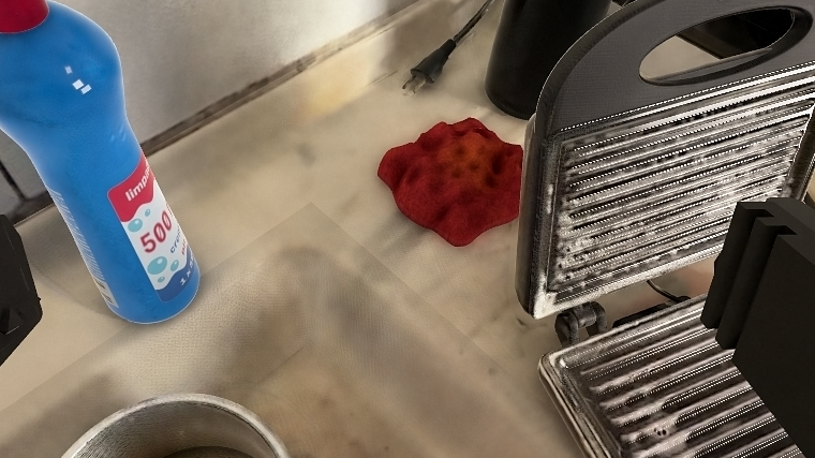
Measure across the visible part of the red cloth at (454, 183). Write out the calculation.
Physical size ≈ 12.2 cm
Endpoints: (401, 212), (521, 147)
Size in pixels = √((521 - 401)² + (212 - 147)²) = 136 px
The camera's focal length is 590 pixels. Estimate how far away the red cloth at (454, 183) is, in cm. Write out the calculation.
Distance from the camera = focal length × physical size / size in pixels = 590 × 12.2 / 136 = 52.9 cm
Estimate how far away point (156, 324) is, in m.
0.429
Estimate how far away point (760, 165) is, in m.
0.393
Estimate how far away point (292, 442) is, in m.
0.486
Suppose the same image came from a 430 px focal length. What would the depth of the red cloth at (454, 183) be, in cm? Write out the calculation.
Distance from the camera = focal length × physical size / size in pixels = 430 × 12.2 / 136 = 38.6 cm
